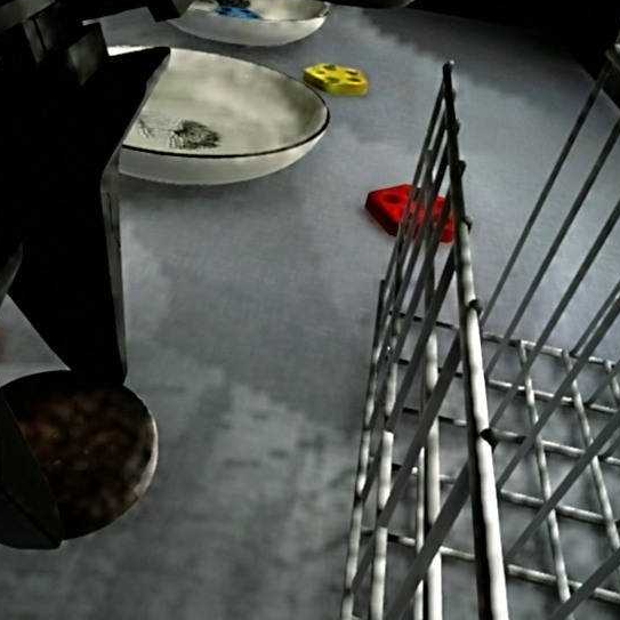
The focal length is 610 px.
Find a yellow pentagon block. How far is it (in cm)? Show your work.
Location: (356, 82)
Edge pixels: (303, 74), (367, 86)
Apparent size = √((367 - 303)² + (86 - 74)²) = 65 px
Actual size ≈ 5.3 cm
Distance from the camera = focal length × actual size / apparent size = 610 × 5.3 / 65 = 49.7 cm
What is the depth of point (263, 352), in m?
0.24
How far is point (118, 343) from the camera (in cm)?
14.9
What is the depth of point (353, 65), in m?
0.56
